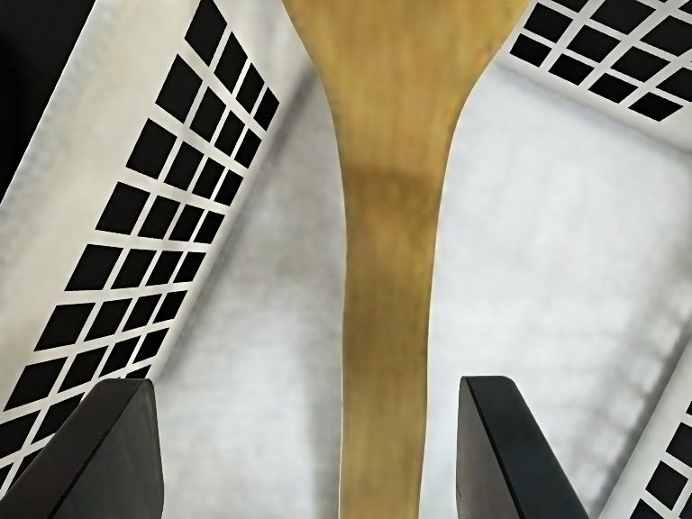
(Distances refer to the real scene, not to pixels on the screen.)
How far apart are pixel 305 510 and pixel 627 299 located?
0.448 feet

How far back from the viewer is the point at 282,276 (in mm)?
217

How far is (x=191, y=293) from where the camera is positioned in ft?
0.699

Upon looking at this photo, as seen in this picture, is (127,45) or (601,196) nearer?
(127,45)

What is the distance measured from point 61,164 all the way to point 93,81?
0.016 metres

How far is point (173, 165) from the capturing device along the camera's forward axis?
0.220m

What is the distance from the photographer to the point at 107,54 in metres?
0.108

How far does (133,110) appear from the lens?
12.3 centimetres

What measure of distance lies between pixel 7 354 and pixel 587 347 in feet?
0.586

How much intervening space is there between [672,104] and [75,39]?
21.5cm

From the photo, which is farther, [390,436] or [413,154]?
[390,436]

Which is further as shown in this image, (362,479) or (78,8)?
(78,8)

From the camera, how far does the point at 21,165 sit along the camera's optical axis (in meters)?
0.106

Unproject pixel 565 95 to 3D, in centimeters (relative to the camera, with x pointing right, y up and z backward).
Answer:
(7.7, 5.7, -21.2)

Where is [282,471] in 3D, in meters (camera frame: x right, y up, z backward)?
(-0.023, -0.076, -0.218)

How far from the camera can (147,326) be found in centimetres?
18.9

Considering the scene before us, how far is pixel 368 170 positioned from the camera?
129 millimetres
